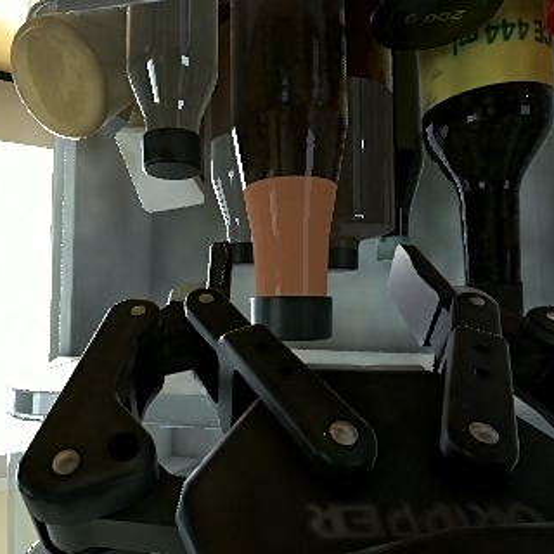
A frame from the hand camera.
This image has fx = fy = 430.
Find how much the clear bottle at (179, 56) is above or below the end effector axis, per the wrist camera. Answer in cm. 7.1 up
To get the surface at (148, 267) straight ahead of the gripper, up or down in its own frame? down
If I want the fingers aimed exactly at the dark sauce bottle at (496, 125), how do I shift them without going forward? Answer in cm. 10.4 right; 4.0 up
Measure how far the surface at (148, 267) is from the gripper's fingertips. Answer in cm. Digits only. 24.0
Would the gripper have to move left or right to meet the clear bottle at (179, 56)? left
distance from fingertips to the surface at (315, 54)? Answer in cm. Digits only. 9.3
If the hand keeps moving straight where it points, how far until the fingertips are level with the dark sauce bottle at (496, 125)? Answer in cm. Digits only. 6.9
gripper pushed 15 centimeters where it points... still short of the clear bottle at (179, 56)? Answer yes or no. no
